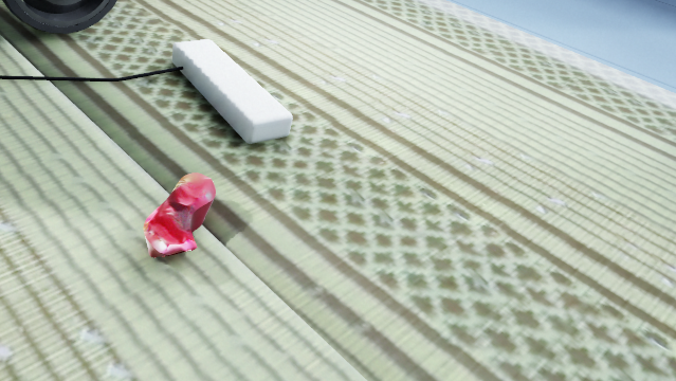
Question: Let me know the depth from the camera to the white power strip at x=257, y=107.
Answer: 0.604 meters

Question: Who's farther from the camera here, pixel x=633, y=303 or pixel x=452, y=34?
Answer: pixel x=452, y=34

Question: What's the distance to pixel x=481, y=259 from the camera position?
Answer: 0.544 meters

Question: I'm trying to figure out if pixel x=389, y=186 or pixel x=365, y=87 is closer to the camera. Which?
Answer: pixel x=389, y=186

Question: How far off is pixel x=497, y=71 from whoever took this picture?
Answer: 0.900 meters

